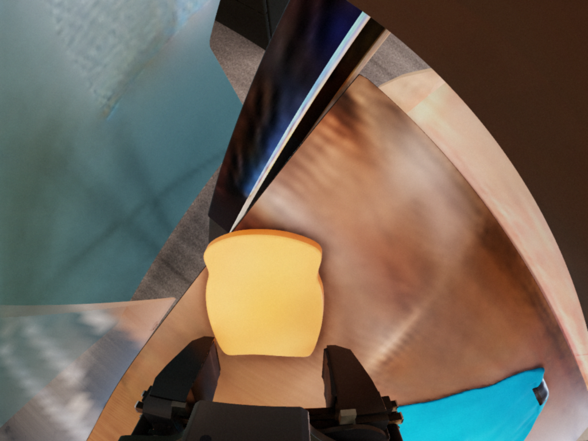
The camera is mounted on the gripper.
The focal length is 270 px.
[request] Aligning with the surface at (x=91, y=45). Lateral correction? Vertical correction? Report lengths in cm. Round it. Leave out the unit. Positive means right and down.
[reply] (-16, -21)
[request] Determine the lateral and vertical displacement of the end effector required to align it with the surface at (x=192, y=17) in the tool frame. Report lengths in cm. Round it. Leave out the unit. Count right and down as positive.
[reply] (-10, -27)
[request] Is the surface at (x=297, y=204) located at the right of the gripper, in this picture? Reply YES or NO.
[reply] YES
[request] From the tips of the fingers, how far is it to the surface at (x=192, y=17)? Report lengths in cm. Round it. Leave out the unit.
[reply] 33
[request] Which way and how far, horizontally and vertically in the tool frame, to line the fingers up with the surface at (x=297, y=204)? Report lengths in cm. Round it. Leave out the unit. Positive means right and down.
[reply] (1, -7)
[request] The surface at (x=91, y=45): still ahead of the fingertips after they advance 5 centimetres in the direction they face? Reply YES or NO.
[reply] YES
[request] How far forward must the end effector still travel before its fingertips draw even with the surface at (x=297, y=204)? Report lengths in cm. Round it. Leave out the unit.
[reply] 2
